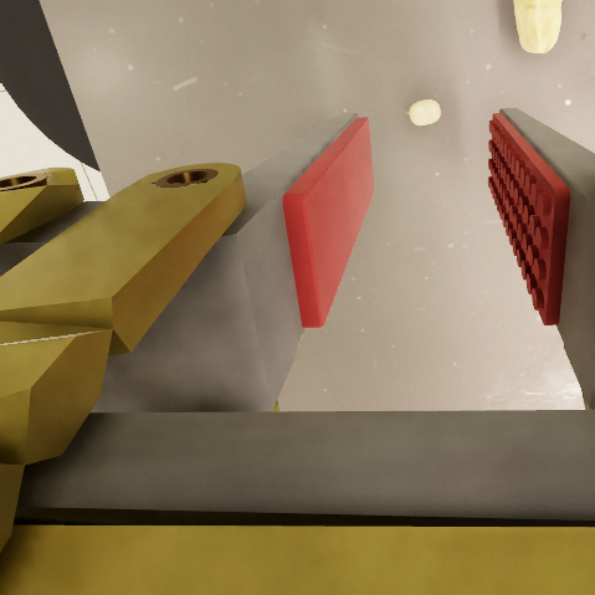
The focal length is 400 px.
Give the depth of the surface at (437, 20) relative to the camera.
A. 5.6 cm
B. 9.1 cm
B.

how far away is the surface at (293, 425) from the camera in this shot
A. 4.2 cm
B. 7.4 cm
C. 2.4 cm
C.

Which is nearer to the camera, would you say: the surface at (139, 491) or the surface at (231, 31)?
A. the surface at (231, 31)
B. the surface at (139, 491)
B.

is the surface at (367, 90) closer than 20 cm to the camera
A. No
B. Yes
B.

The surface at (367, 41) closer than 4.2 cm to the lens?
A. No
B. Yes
A.

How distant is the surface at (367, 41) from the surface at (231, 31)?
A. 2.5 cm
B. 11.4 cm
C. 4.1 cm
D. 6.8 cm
C.

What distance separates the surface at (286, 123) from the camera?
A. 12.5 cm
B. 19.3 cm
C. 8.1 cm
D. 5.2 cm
A.

